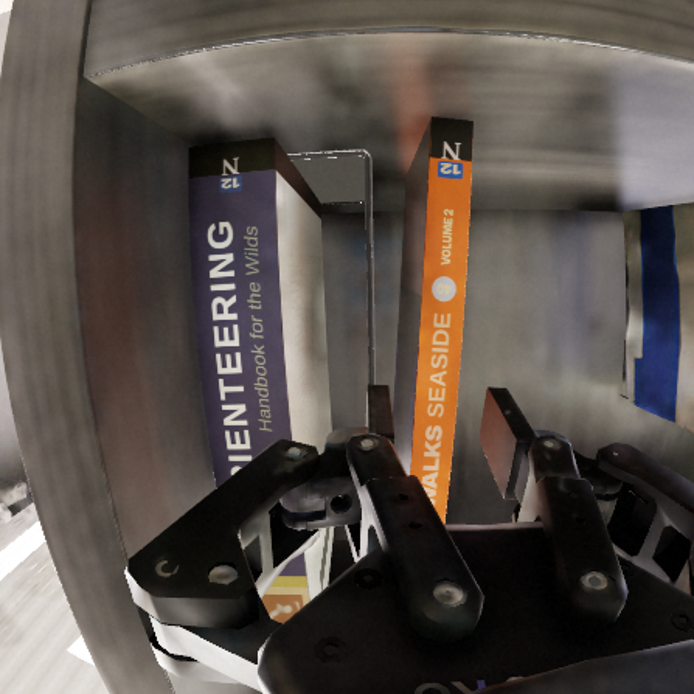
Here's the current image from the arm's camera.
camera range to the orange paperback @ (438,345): 16 cm
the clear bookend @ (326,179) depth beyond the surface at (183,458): 10 cm
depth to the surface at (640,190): 29 cm
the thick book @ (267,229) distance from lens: 17 cm
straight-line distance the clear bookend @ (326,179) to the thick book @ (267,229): 11 cm
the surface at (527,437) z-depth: 13 cm
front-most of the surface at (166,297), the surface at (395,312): the surface at (166,297)
